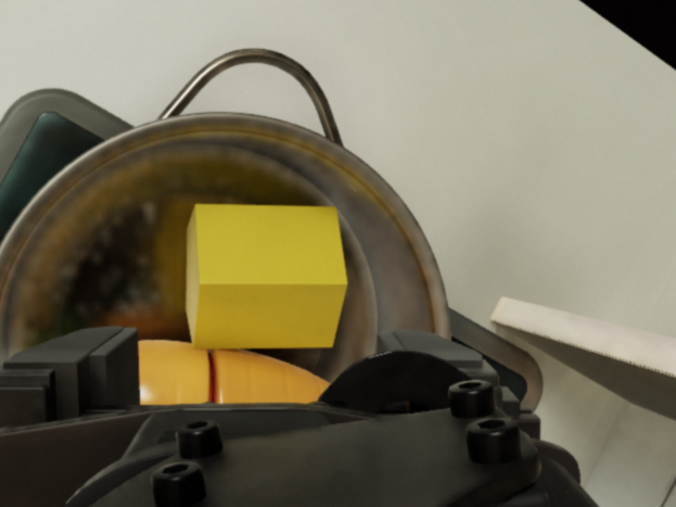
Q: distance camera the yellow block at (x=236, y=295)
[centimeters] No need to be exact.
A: ~25 centimeters.
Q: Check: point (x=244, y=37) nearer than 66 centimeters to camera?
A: Yes.
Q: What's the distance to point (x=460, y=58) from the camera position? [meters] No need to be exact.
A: ~0.31 meters.
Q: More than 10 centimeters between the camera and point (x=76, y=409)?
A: Yes.
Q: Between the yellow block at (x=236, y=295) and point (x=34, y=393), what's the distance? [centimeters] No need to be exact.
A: ~10 centimeters.
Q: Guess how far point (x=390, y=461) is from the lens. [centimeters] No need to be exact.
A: ~7 centimeters.
